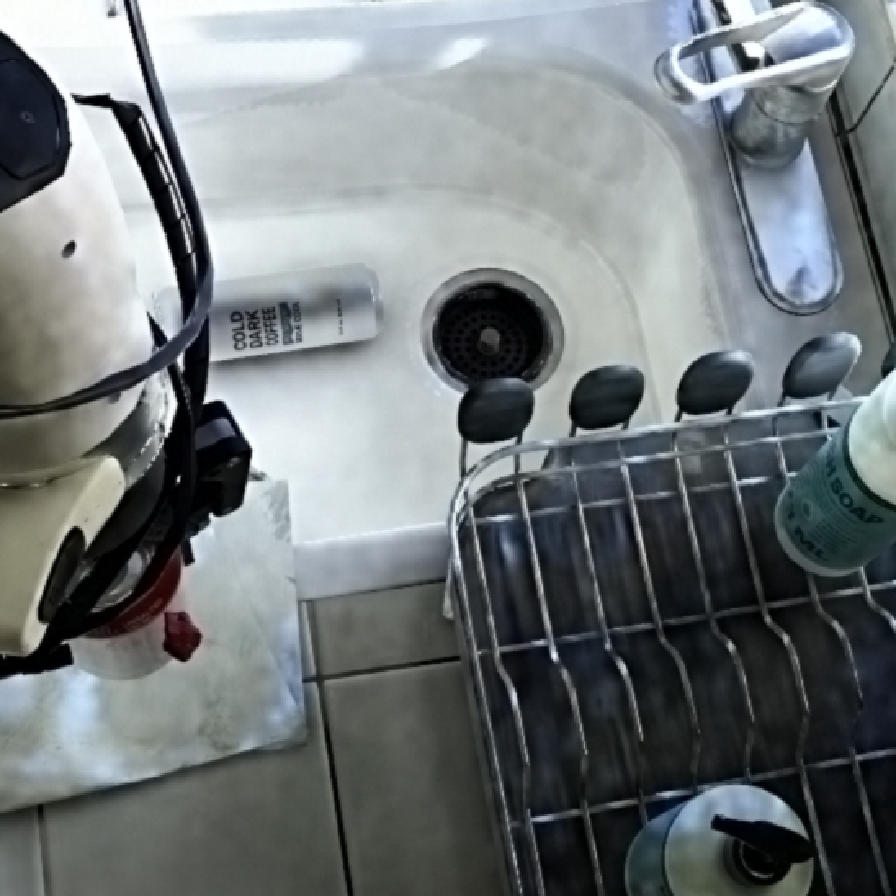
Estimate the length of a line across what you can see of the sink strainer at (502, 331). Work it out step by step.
Physical size: about 8.7 cm
Edges: (433, 341), (545, 326)
Size in pixels = sqrt((545 - 433)^2 + (341 - 326)^2) = 113 px
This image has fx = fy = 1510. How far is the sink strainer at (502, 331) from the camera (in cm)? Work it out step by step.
Depth = focal length * physical size / size in pixels = 1510 * 8.7 / 113 = 116.3 cm
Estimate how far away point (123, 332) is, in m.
0.448
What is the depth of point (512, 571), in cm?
85.1
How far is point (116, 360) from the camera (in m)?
0.463
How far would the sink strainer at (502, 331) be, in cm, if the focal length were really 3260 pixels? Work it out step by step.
Depth = focal length * physical size / size in pixels = 3260 * 8.7 / 113 = 251.0 cm
